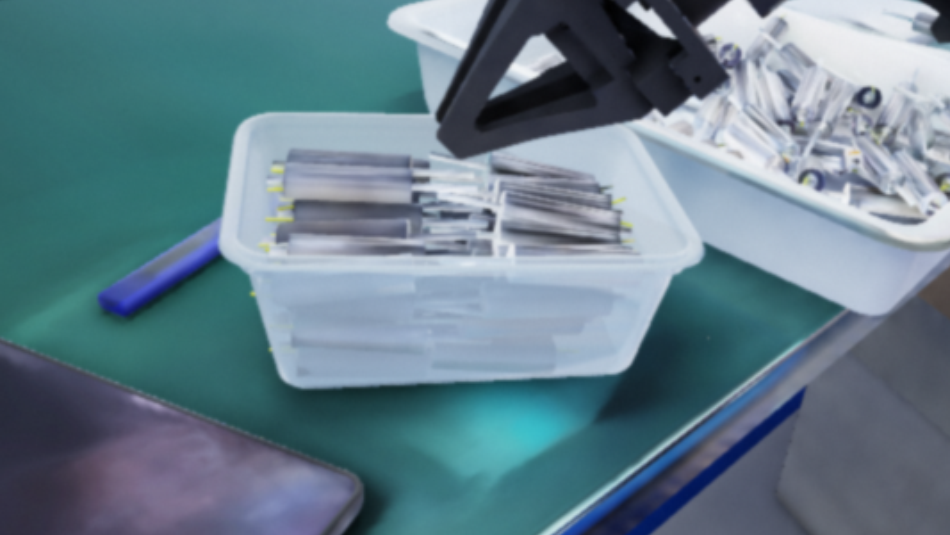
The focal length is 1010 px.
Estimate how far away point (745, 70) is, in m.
0.641
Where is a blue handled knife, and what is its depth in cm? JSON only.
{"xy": [123, 300], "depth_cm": 42.2}
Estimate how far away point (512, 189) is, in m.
0.424
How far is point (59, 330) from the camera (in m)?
0.414
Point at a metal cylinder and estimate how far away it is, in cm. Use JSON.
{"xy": [393, 186], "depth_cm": 40.1}
